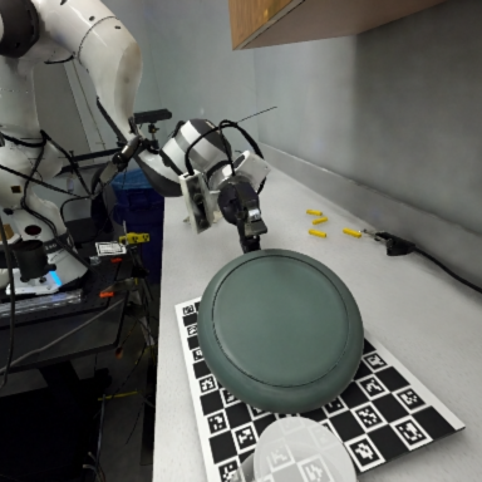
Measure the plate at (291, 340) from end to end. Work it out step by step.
Physical span ≈ 23.3 cm
Edges: (197, 331), (364, 331)
Span in the image = 364 - 197 = 167 px
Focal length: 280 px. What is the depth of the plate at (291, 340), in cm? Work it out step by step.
Depth = focal length · physical span / span in the image = 280 · 23.3 / 167 = 39.1 cm
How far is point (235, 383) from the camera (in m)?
0.369
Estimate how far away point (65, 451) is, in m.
1.025
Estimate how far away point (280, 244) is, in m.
0.805
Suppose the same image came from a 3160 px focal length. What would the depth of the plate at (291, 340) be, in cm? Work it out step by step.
Depth = focal length · physical span / span in the image = 3160 · 23.3 / 167 = 440.9 cm
